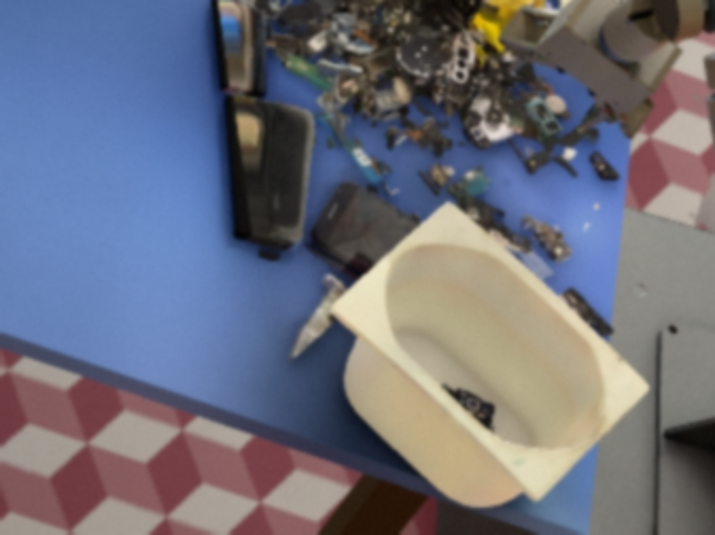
- Before I pick it up, is the phone near x=268, y=211 wider than 4 cm?
(1) Yes
(2) No
- (1) Yes
- Before I do anything, I need to know how wide the white plastic tub near x=461, y=287 is.
(1) 20 cm
(2) 39 cm
(3) 75 cm
- (1) 20 cm
- From where this photo was taken, how far away is the phone near x=268, y=211?
(1) 594 cm
(2) 364 cm
(3) 223 cm
(4) 969 cm
- (2) 364 cm
